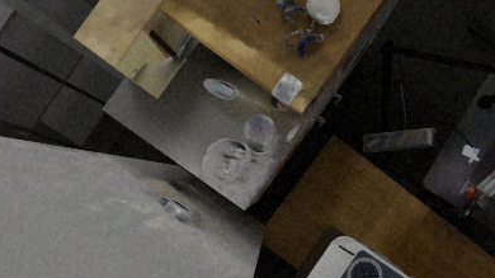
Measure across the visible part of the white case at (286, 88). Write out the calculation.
True size ≈ 5.0 cm
Edges: (279, 99), (295, 78)
Size in pixels = √((295 - 279)² + (99 - 78)²) = 26 px
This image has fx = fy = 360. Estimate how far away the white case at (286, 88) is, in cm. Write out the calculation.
Depth = focal length · true size / size in pixels = 360 · 5.0 / 26 = 69.2 cm
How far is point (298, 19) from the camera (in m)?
0.70
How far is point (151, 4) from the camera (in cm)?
69.5
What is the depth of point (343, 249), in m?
1.19
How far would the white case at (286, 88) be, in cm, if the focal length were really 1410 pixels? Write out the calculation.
Depth = focal length · true size / size in pixels = 1410 · 5.0 / 26 = 271.2 cm
